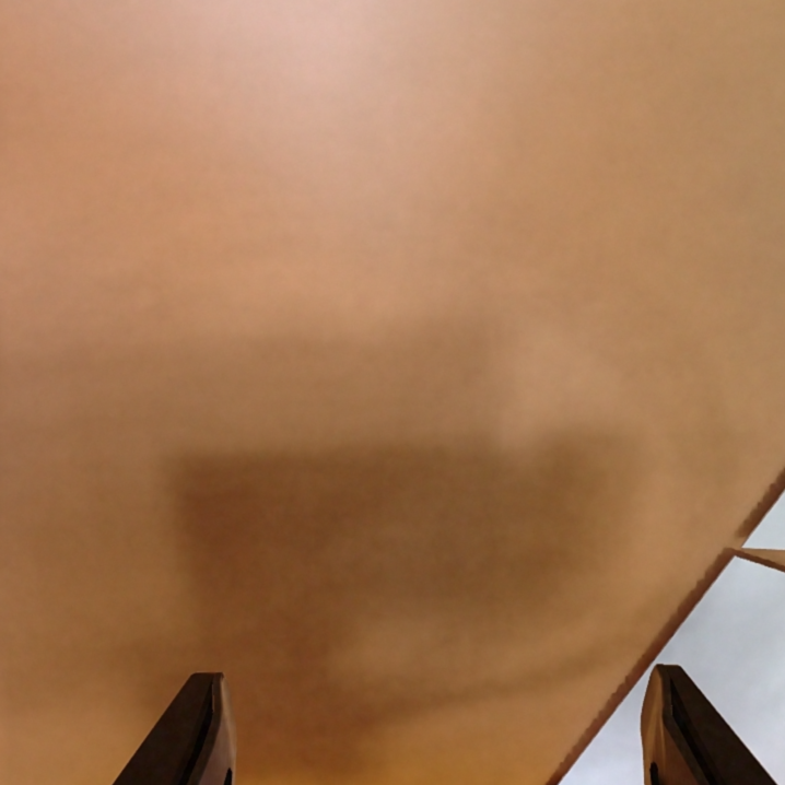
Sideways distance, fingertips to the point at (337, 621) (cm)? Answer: 2.4 centimetres to the left to line up with the point at (337, 621).
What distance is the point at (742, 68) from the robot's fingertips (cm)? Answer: Roughly 13.3 centimetres.
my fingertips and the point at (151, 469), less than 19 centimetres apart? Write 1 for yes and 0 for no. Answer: 1
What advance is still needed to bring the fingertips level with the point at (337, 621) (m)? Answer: 0.070 metres in the pointing direction.
